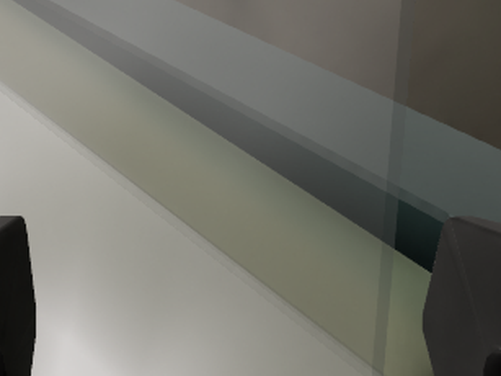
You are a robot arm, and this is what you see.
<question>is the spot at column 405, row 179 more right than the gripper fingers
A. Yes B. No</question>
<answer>A</answer>
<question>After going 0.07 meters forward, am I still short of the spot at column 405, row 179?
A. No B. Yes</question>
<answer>A</answer>
